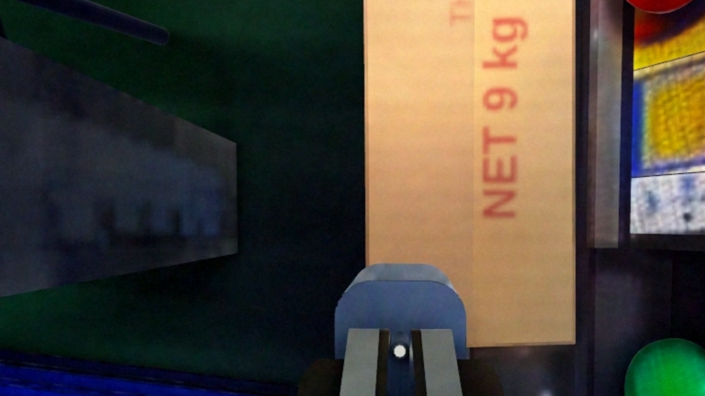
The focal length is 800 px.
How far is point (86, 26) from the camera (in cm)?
101.3
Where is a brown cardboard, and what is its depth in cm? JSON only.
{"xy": [510, 202], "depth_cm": 30.5}
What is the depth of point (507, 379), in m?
0.32
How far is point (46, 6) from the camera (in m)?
0.74
